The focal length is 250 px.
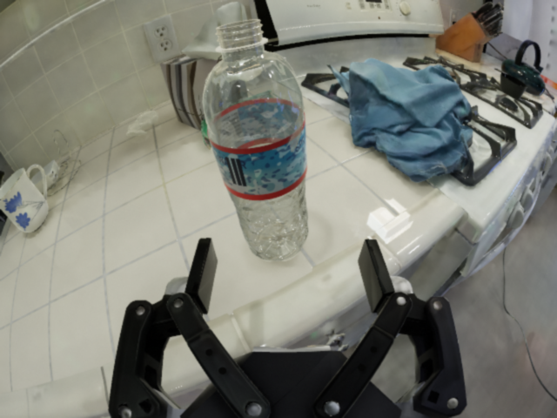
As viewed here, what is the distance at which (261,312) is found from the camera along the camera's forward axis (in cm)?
20.2

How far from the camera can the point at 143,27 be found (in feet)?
1.341

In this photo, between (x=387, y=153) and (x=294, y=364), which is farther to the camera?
(x=387, y=153)

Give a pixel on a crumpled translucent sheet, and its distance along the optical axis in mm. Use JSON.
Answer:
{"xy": [139, 125], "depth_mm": 452}

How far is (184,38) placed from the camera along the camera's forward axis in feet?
1.572

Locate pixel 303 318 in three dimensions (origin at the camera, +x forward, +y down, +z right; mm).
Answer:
(192, 91, 21)

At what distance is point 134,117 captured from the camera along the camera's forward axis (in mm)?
540

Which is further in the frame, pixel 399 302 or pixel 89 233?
pixel 89 233

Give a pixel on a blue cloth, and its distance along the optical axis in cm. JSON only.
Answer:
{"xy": [405, 132], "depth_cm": 30.7}

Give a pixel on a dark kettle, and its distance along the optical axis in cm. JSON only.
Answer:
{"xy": [509, 67], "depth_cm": 51.6}

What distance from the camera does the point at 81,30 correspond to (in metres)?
0.328

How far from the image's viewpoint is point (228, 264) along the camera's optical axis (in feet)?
0.779

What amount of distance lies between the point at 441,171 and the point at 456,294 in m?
1.125

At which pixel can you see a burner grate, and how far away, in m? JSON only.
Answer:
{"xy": [467, 87], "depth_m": 0.491}

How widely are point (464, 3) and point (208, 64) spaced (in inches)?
56.48

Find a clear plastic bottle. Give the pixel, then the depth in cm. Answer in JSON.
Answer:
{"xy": [266, 112], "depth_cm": 11.7}

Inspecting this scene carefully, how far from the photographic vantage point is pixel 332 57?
0.596 metres

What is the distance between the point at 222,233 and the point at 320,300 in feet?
0.412

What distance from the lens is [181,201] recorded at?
0.998ft

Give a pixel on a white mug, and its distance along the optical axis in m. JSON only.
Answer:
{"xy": [30, 207], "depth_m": 0.279}

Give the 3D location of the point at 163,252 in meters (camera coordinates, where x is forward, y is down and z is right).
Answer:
(0.254, 0.049, -0.128)

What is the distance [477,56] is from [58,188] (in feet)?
4.842
